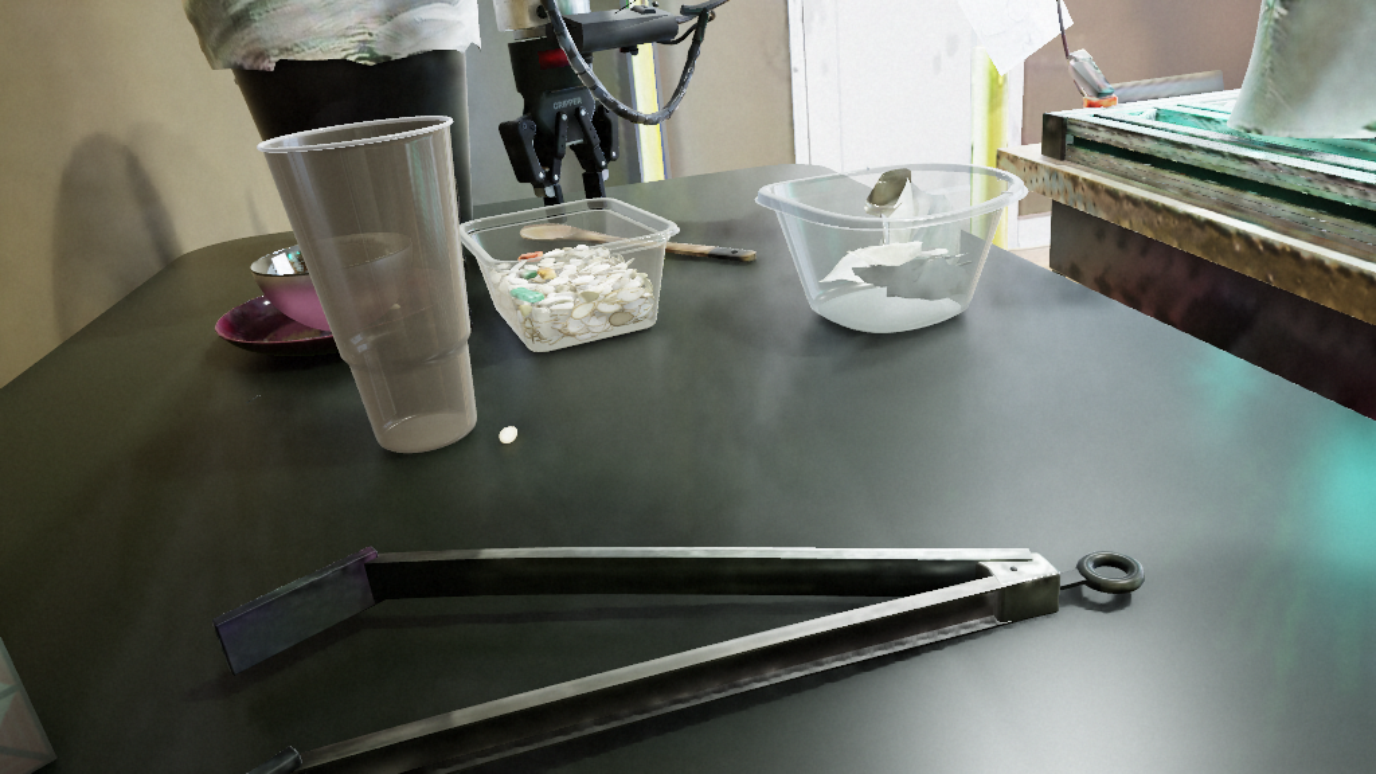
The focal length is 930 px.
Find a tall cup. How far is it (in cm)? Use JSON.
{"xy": [358, 238], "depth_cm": 45.9}
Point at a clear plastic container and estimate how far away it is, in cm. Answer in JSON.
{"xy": [952, 257], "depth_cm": 59.0}
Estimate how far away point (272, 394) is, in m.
0.64
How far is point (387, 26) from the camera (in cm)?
87.4
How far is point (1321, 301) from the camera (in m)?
0.52
